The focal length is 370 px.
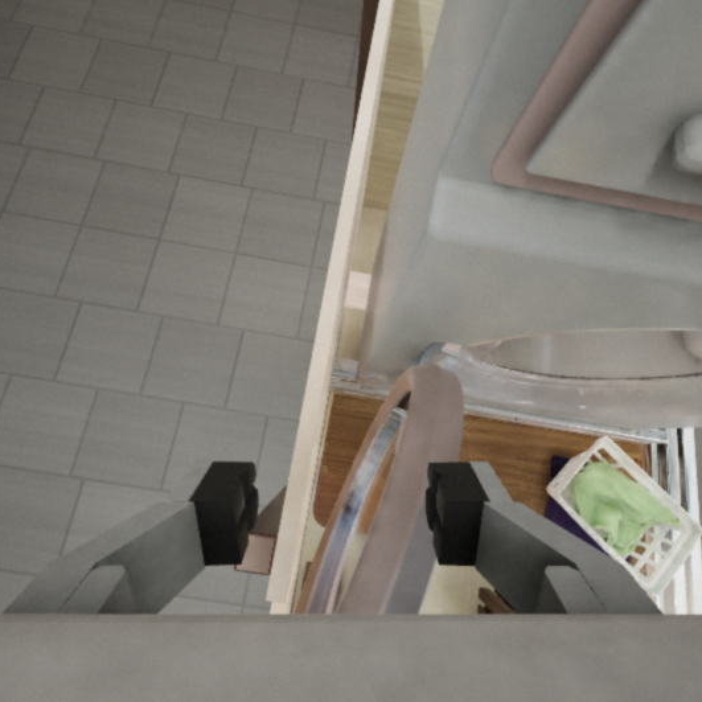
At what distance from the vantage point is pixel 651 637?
0.041 m

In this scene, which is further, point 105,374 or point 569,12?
point 105,374

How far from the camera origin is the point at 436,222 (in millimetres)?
129

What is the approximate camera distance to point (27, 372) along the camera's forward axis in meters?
1.306

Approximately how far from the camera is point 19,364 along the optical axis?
1.311 metres

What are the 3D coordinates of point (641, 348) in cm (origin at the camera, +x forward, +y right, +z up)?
(37.7, 30.0, 0.2)

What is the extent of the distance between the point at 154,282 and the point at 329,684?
160.5cm

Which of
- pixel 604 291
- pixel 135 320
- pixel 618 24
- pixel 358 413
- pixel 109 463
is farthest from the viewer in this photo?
pixel 135 320

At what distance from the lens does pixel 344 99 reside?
5.559 ft

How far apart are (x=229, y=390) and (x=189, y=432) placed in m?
0.198

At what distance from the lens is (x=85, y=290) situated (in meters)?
1.394

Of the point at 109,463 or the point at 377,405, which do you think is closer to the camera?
the point at 377,405

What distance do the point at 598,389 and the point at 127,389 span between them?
1414 mm

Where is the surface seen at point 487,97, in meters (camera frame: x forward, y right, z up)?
(0.098, 0.036, 0.067)

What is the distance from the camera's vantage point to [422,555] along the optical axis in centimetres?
14.2

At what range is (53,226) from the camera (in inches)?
57.00

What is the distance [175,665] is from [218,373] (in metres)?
1.395

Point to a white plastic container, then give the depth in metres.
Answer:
(689, 534), 0.415 metres
